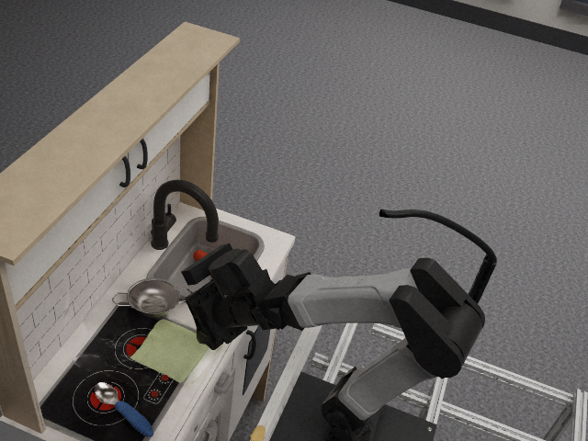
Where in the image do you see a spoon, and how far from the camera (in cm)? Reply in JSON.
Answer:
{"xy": [109, 394], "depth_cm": 114.7}

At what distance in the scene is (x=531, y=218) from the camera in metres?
2.68

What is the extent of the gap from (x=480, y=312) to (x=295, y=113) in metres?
2.25

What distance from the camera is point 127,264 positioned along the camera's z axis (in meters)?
1.37

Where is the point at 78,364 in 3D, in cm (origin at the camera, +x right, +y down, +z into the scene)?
(-37.8, 25.2, 118.5)

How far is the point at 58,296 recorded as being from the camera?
1.14 meters

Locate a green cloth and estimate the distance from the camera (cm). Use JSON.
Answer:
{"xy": [176, 344], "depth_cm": 123.4}

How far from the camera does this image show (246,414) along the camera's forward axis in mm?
1878

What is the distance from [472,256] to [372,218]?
0.39 m

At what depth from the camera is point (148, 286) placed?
4.332ft

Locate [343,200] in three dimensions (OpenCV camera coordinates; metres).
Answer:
(0.190, -0.077, 2.616)

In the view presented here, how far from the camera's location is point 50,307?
113.0 cm

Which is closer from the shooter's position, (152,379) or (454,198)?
(152,379)

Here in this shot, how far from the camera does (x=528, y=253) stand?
2522 millimetres

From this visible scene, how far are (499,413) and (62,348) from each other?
132.1 centimetres

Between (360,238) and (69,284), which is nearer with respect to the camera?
(69,284)

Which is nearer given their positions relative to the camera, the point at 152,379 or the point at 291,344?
the point at 152,379

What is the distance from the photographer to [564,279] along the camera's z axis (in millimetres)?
2439

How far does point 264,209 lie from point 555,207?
47.17 inches

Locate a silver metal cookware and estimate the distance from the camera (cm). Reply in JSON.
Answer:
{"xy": [147, 296], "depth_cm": 131.7}
